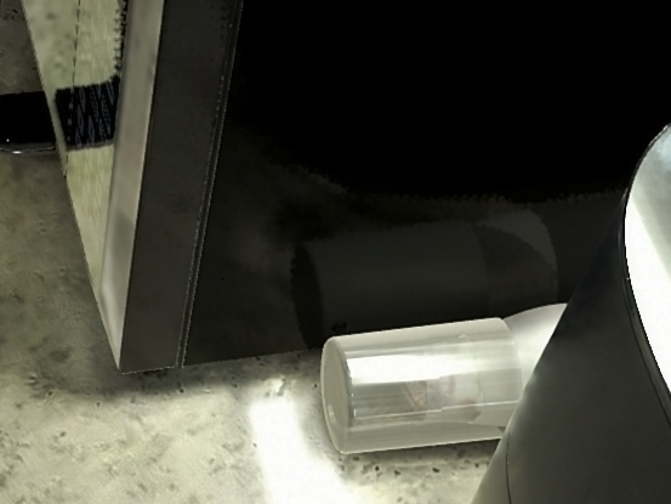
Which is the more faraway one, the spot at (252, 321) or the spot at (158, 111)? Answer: The spot at (252, 321), I'd say.
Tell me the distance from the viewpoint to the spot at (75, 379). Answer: 98 centimeters from the camera.
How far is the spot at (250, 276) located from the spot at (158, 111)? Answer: That's roughly 12 centimeters.
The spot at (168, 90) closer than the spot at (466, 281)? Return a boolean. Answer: True
